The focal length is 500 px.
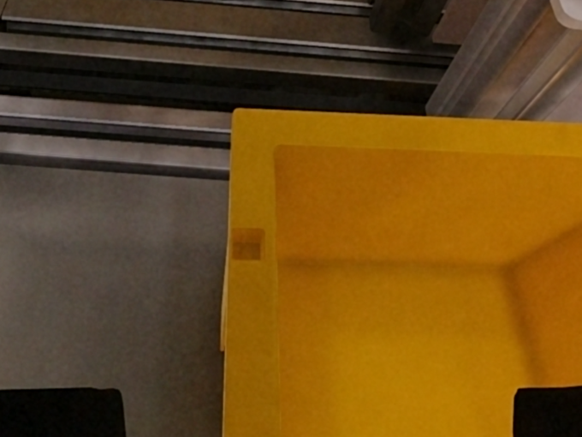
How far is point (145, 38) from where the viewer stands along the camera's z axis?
0.23 meters

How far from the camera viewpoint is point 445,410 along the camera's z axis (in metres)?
0.17

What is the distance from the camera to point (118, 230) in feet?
0.60

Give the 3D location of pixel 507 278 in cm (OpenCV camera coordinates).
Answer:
(7.9, 2.2, 19.4)

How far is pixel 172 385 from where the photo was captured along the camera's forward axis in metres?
0.16

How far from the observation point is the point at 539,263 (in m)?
0.18

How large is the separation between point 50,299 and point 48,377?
0.03m

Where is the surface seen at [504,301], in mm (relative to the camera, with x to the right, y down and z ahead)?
(76, 29, 190)

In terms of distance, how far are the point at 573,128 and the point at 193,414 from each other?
0.443ft

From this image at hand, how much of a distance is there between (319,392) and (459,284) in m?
0.07

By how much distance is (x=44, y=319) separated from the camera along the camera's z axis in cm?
16.5

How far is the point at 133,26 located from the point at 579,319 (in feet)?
0.69

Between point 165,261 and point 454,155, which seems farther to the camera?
point 165,261

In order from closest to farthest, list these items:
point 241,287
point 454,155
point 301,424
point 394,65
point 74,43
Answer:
point 241,287 → point 454,155 → point 301,424 → point 74,43 → point 394,65

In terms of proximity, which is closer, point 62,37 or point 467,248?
point 467,248

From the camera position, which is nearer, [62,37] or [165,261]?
[165,261]

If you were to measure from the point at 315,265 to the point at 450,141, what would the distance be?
0.08 metres

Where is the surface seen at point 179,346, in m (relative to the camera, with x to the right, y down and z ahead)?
(-0.038, 0.043, 0.169)

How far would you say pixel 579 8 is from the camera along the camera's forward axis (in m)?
0.14

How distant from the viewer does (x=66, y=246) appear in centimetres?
17.7

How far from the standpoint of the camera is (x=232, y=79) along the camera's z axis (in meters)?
0.23

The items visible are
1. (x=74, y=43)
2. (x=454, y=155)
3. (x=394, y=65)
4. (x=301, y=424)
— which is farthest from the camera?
(x=394, y=65)

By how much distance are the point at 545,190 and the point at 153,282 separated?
12.6 centimetres
